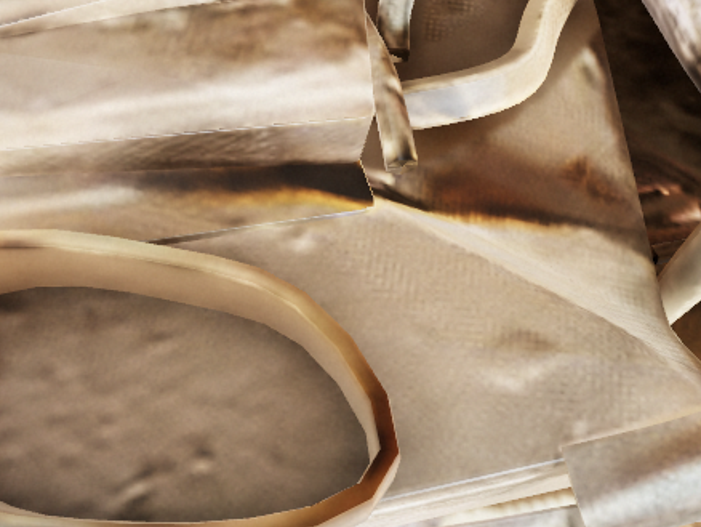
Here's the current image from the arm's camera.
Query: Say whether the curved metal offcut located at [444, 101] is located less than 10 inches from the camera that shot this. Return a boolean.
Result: true
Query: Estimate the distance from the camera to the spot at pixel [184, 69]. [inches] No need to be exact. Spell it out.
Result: seven inches
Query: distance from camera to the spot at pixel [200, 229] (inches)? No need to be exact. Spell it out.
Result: eight inches
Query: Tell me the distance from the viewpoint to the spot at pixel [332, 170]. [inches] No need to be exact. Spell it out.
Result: eight inches
